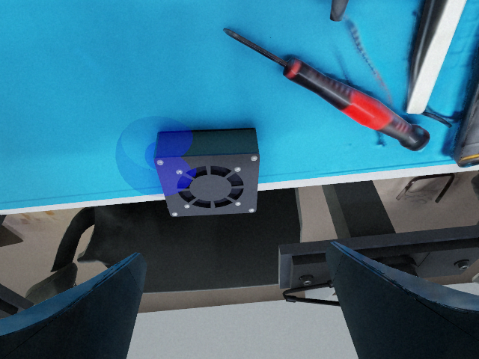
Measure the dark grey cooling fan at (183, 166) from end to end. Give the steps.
True span ≈ 8.7 cm
Endpoints: (116, 162), (258, 172)
Span in the image = √((258 - 116)² + (172 - 162)²) = 142 px
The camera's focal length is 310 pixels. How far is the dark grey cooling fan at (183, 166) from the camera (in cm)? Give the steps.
Distance = focal length × true span / span in the image = 310 × 8.7 / 142 = 19.0 cm
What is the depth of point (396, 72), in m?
0.175
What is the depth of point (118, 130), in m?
0.195
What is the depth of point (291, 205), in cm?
86.4
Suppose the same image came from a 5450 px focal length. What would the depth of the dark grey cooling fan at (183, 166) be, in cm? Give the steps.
Distance = focal length × true span / span in the image = 5450 × 8.7 / 142 = 333.9 cm
